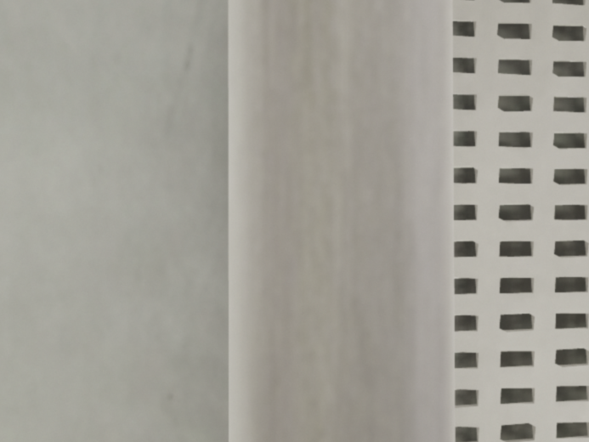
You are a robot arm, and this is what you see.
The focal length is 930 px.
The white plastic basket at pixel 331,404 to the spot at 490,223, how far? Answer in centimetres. 12.0
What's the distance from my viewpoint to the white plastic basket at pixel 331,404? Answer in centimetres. 6.5
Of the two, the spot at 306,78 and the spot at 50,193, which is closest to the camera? spot at 306,78
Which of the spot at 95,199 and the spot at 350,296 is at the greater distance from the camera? spot at 95,199
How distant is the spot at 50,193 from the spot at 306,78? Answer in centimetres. 11.8
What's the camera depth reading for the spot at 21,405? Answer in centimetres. 17.4
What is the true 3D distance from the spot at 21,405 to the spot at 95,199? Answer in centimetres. 4.1
